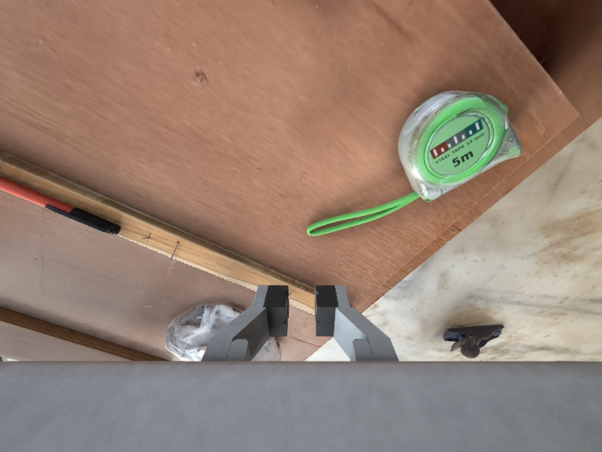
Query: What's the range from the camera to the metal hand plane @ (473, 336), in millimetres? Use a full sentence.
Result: From the viewpoint of this photo, the metal hand plane @ (473, 336) is 514 millimetres away.
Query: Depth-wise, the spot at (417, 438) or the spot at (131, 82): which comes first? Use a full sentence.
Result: For the spot at (417, 438) versus the spot at (131, 82), closer to the camera is the spot at (417, 438).
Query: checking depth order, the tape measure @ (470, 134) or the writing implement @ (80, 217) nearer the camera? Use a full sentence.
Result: Comparing the tape measure @ (470, 134) with the writing implement @ (80, 217), the nearer to the camera is the tape measure.
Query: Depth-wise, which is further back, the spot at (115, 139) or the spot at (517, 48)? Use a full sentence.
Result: Looking at the spot at (115, 139) and the spot at (517, 48), the one further back is the spot at (115, 139).
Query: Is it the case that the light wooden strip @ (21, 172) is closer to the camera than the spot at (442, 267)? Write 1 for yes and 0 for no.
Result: 1
